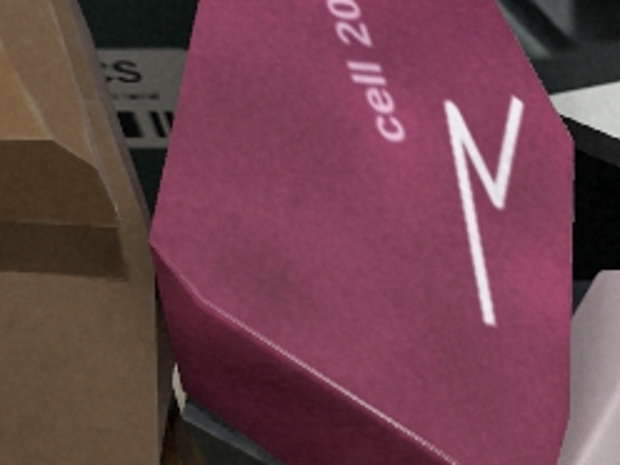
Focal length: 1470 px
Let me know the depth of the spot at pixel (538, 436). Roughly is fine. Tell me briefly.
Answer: 22 centimetres.
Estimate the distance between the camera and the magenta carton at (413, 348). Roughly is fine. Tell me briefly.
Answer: That's 22 centimetres.
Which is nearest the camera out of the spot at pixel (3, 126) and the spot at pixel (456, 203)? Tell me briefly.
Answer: I'd say the spot at pixel (3, 126).
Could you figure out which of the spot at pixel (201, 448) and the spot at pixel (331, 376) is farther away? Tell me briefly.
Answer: The spot at pixel (201, 448) lies farther out.
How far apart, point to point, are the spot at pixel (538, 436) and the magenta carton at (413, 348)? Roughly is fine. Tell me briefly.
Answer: Somewhere around 2 centimetres.
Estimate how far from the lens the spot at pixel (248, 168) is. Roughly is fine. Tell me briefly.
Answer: That's 23 centimetres.
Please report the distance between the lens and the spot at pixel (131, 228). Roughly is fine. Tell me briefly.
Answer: The camera is 23 centimetres from the spot at pixel (131, 228).
